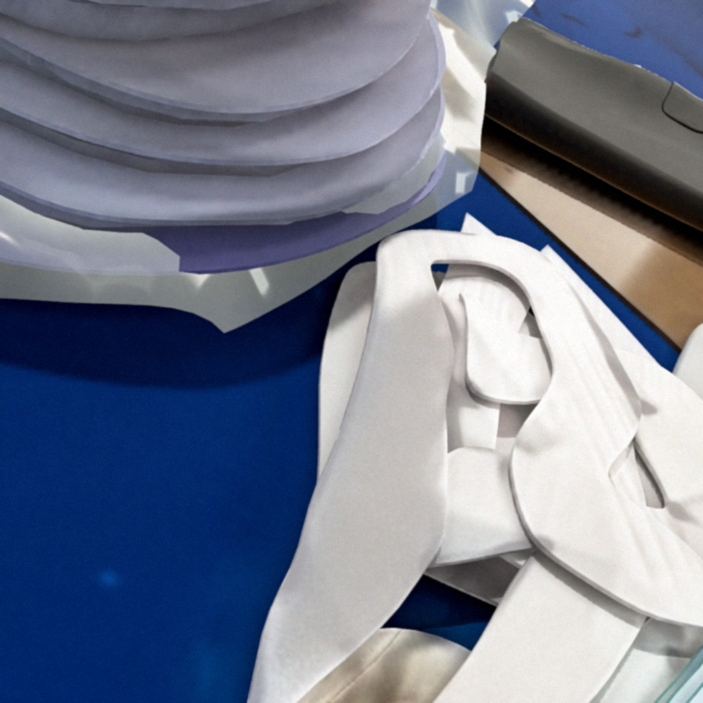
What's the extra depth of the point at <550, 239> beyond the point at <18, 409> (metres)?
0.100 metres
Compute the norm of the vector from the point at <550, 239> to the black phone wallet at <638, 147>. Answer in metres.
0.056 metres
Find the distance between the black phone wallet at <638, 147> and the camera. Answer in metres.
0.286 metres
